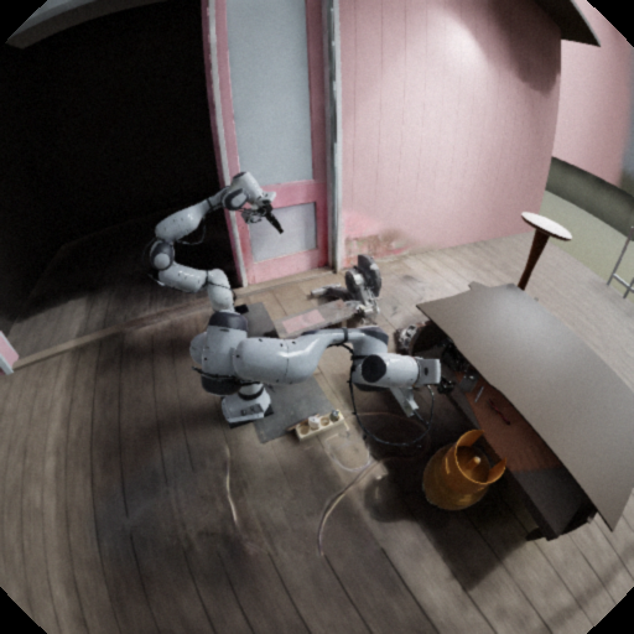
est. distance the orange gas bottle seen at (x=451, y=482) to the cream rectangular block seen at (x=306, y=430) - 0.61 m
estimated depth of the cream rectangular block seen at (x=306, y=430) - 1.12 m
spatial distance pixel (x=87, y=533) to pixel (x=249, y=388) - 1.01 m
pixel (x=285, y=218) to pixel (x=155, y=372) dist - 1.20 m
closer: pixel (x=227, y=121) or the orange gas bottle seen at (x=451, y=482) - The orange gas bottle seen at (x=451, y=482)
point-to-point distance pixel (x=310, y=409)–pixel (x=227, y=121) - 1.51 m
pixel (x=249, y=388) depth estimate - 1.07 m
camera range to pixel (x=285, y=218) - 1.74 m
